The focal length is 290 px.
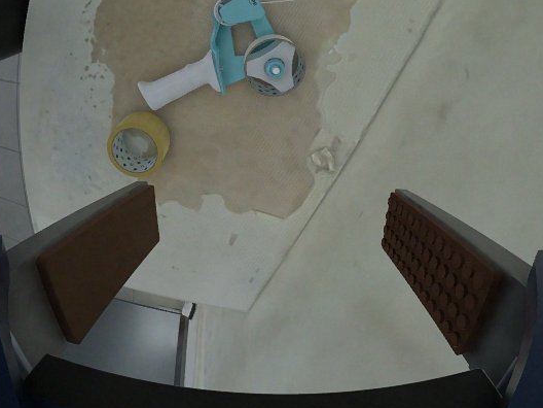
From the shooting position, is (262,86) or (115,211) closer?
(115,211)

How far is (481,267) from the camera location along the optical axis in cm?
4.1

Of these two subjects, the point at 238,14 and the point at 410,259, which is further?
the point at 238,14

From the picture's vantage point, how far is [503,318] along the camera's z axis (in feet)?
0.115

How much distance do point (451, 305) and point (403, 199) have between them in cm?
3.9

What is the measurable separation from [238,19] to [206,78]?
93mm

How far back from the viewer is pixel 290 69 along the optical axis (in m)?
0.348

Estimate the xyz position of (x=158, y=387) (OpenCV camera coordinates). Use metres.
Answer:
(-0.010, 0.015, 0.019)

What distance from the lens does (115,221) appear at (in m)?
0.064

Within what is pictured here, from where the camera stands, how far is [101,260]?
0.187ft

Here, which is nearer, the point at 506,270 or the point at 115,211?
the point at 506,270

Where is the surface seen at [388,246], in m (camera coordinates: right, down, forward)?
(0.037, 0.014, 0.086)

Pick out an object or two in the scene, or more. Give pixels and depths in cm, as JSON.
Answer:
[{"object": "pale angular scrap", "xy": [327, 162], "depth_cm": 48.4}, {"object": "yellow tape roll", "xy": [145, 169], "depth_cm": 42.9}]

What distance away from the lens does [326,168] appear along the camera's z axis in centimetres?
49.5

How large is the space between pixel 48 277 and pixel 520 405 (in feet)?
0.208

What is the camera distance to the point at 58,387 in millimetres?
17

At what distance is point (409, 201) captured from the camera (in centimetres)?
7.8
